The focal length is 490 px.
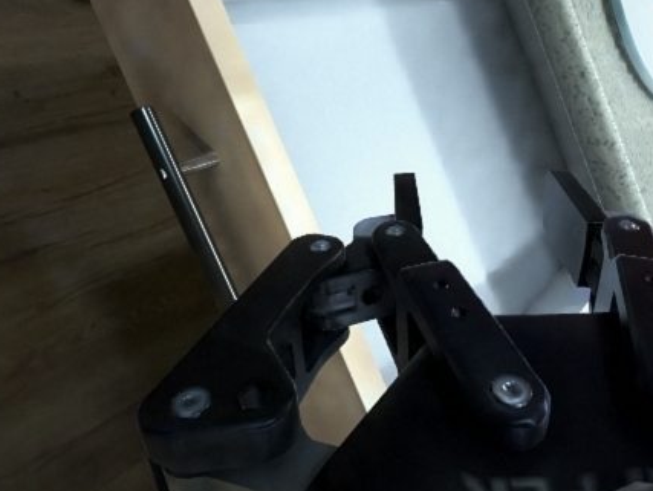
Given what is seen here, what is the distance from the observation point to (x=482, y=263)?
18.63 inches

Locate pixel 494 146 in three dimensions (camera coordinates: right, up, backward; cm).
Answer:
(18.6, 10.9, -50.9)

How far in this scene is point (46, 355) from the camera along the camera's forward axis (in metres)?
0.937

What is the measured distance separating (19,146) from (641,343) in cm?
105.5

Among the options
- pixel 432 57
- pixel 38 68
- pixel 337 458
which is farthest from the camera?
pixel 38 68

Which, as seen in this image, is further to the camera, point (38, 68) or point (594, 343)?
point (38, 68)

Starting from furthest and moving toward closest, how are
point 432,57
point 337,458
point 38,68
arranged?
point 38,68, point 432,57, point 337,458

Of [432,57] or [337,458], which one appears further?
[432,57]

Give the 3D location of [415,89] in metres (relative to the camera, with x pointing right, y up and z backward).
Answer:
(0.086, 0.150, -0.449)

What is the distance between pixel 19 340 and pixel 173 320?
0.242 meters

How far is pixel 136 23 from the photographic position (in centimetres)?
29.7

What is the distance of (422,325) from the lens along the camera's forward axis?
3.54 inches

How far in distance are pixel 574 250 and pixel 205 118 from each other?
0.701 ft

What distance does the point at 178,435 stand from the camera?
0.079 m

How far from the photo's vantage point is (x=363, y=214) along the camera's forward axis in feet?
1.305

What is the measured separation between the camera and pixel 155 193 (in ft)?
3.448

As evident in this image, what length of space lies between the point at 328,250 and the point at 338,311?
17mm

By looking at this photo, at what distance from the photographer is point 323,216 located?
1.236 feet

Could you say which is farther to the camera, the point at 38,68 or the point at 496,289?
the point at 38,68

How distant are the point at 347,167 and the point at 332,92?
6.3cm

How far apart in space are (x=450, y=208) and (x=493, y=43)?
0.749 ft

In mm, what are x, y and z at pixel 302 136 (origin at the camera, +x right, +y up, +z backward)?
(-16, 84, -373)

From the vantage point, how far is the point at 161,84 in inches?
12.00
